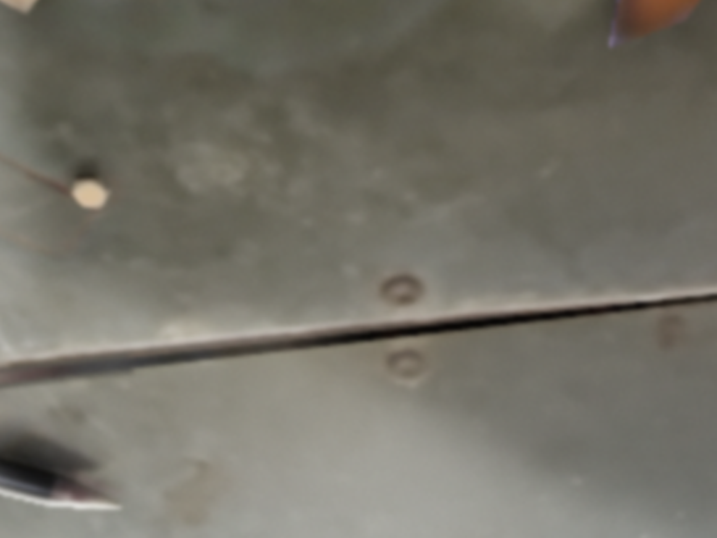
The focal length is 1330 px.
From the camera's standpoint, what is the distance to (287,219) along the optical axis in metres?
0.27

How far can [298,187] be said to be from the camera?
261mm

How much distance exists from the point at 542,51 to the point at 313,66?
0.04 meters

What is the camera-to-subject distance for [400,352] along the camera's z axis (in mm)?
288

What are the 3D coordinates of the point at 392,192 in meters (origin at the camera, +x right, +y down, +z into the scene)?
(0.007, -0.015, 0.262)

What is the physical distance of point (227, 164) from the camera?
25.7 centimetres

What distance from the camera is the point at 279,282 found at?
27.5cm

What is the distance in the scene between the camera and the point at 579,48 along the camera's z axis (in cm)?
24.2

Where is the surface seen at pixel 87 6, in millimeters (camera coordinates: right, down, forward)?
(-49, -47, 236)

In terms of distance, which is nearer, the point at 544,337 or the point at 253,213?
the point at 253,213

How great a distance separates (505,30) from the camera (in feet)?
0.79

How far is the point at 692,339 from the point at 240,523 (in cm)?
11.6

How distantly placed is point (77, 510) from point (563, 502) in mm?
116

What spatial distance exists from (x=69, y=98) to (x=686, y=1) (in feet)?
0.37

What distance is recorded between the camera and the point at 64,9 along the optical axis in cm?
23.6

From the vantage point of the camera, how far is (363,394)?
0.29 m

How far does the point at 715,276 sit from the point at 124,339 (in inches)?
4.93

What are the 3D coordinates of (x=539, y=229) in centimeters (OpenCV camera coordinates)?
(3.6, -0.8, 26.8)
